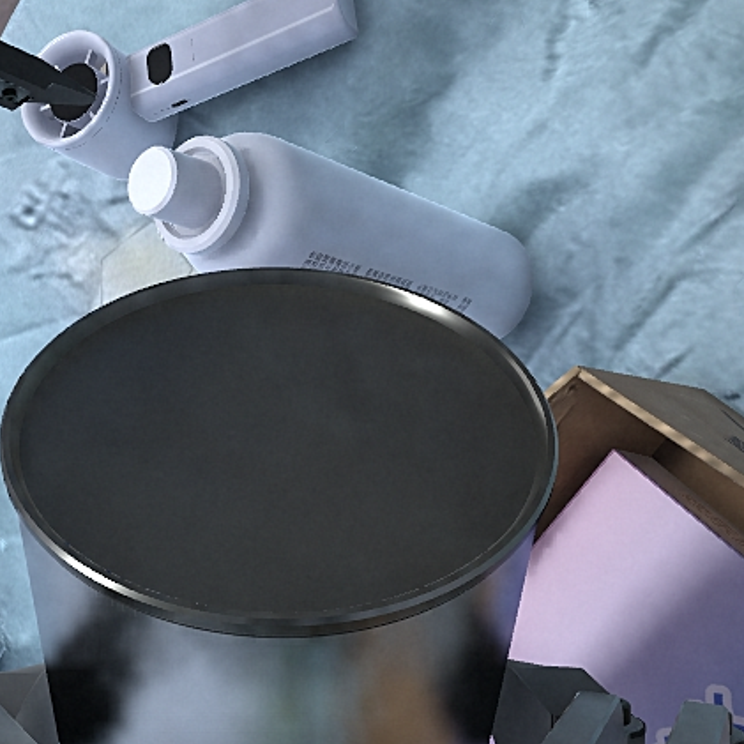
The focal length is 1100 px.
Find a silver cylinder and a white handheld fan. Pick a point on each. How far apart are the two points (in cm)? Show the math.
Silver cylinder: pixel (299, 576), depth: about 14.5 cm
White handheld fan: pixel (158, 96), depth: about 49.3 cm
Gap in the image plane: about 16.0 cm
Depth gap = 49.3 - 14.5 = 34.8 cm
Total distance = sqrt(gap in the image plane^2 + depth gap^2) = sqrt(16.0^2 + 34.8^2) = 38.3 cm
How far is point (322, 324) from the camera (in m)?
0.191
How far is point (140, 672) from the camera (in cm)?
15.1
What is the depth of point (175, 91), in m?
0.489
